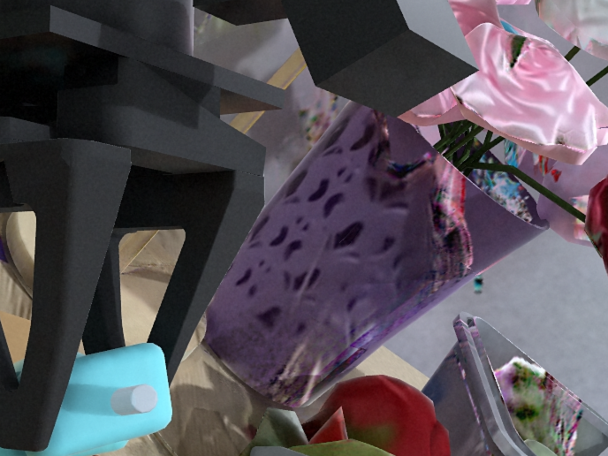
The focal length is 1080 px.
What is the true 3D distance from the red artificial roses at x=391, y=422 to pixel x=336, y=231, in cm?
~10.2 cm
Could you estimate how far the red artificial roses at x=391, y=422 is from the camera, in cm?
~55.4 cm
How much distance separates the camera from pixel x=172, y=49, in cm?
~27.4 cm
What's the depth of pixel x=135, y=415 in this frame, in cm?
~28.0 cm
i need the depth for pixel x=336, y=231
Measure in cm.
~56.6 cm
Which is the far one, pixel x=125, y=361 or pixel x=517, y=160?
pixel x=517, y=160
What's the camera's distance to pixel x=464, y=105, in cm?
~47.6 cm
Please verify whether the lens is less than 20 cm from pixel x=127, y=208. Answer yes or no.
no
